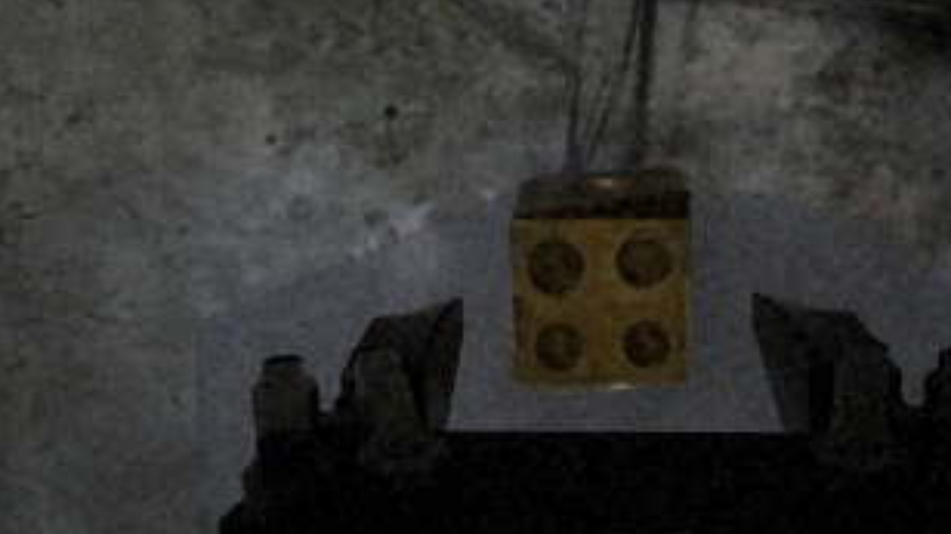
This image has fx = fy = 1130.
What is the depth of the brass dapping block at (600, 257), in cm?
26.0
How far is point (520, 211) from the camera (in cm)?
23.8
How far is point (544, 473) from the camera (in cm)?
13.7
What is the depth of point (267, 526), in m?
0.123
